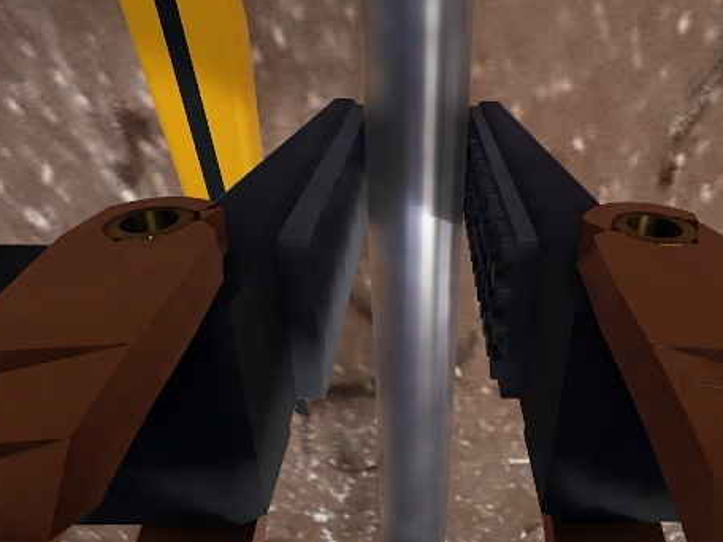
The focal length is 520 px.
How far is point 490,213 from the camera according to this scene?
60 mm

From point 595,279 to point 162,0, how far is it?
12.3 centimetres

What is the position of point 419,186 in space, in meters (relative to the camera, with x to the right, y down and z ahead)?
(0.010, -0.015, 0.090)

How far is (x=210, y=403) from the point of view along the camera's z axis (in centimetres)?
4.2

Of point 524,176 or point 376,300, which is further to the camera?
point 376,300

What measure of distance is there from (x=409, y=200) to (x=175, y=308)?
0.210 ft

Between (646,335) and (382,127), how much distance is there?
68 mm

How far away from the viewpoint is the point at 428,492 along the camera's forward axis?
13.2 cm

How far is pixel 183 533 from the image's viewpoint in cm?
4.9

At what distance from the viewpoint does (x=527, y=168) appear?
6.3cm

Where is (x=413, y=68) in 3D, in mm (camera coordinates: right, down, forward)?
(8, -32, 80)

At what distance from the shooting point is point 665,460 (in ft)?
0.07

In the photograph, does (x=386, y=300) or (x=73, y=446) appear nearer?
(x=73, y=446)

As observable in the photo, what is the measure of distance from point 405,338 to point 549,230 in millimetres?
63

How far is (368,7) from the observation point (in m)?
0.08

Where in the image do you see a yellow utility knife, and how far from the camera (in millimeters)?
[210, 43], 126 millimeters

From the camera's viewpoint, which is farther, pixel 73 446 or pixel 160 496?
pixel 160 496

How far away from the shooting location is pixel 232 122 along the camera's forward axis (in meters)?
0.14

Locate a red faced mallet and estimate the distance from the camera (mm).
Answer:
[414, 314], 103 mm
